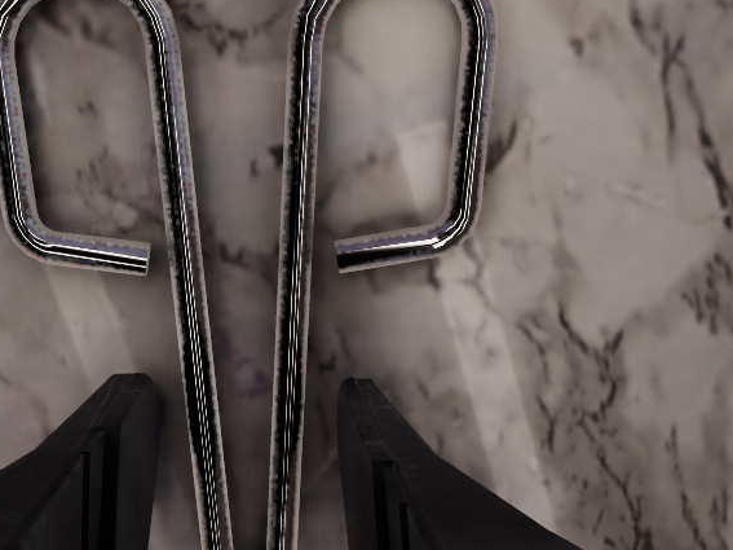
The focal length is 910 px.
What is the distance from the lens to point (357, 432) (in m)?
0.121

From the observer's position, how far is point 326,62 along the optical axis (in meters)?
0.141

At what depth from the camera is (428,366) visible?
0.156 m

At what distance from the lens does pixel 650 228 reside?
153mm

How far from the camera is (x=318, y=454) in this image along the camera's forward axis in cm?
15.9

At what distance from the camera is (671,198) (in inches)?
5.99

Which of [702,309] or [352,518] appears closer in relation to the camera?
[352,518]

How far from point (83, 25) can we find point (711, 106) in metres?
0.099

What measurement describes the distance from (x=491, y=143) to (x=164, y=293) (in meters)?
0.058

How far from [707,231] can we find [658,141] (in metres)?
0.017

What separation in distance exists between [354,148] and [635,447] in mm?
72

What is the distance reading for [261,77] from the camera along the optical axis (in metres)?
0.140

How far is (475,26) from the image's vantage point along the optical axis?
136 mm

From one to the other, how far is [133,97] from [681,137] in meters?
0.087

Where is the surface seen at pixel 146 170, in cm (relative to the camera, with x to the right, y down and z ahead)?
(-3.5, -1.7, 14.2)

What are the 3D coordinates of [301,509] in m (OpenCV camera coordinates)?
(-0.012, 0.041, 0.161)

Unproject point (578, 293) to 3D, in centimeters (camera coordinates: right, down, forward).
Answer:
(3.5, 0.3, 15.5)

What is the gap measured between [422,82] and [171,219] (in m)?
0.045

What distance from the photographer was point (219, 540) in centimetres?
15.1

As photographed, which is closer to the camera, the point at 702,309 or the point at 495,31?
the point at 495,31
